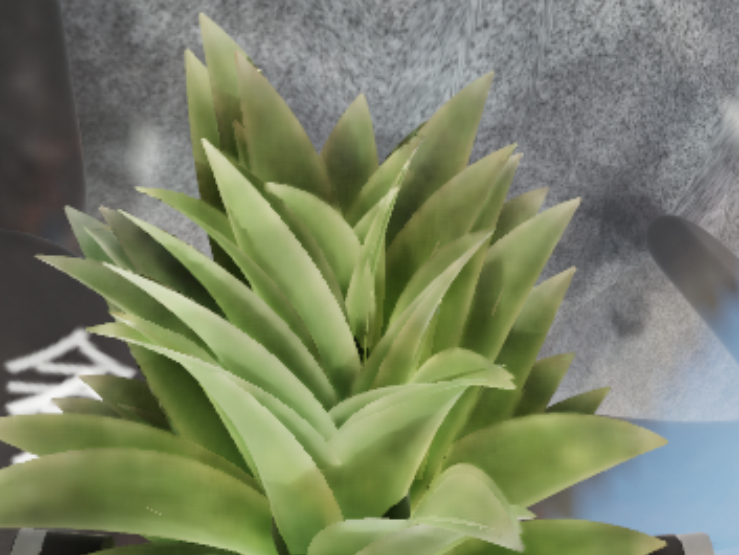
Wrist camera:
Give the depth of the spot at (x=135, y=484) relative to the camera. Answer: Roughly 0.091 metres.
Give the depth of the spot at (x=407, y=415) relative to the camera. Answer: Roughly 0.078 metres.
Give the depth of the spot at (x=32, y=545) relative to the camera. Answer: Roughly 0.111 metres.
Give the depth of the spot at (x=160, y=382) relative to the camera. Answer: Roughly 0.103 metres.
